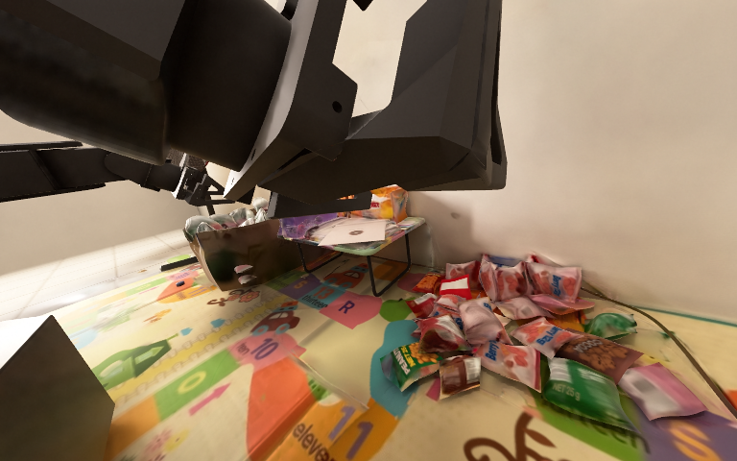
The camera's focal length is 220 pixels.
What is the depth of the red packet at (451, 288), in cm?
57.2
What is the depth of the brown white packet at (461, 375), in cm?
38.4
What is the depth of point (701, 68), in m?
0.345
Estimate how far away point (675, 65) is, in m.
0.359
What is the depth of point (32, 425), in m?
0.250
